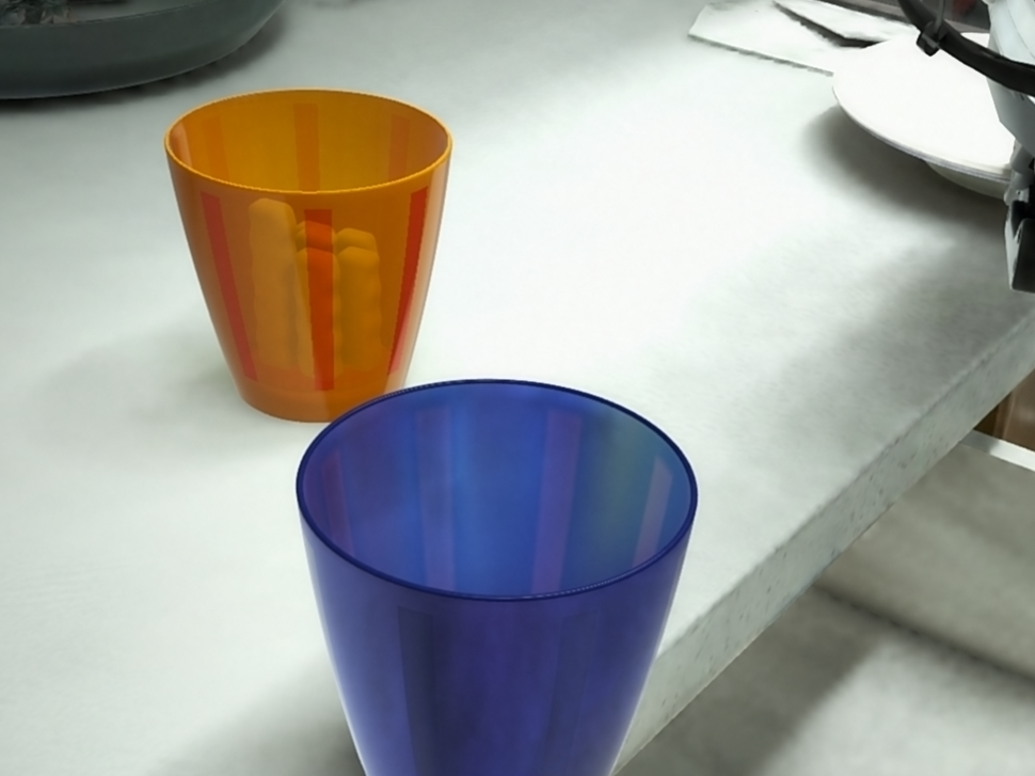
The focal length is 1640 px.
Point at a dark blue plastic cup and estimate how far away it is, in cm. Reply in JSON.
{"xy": [458, 532], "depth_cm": 36.4}
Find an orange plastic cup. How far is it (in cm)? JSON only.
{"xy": [330, 176], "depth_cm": 50.4}
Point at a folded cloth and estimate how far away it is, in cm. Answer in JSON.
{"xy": [751, 29], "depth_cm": 82.9}
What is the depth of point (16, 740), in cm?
36.2
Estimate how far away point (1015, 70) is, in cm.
40.0
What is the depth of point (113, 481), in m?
0.449
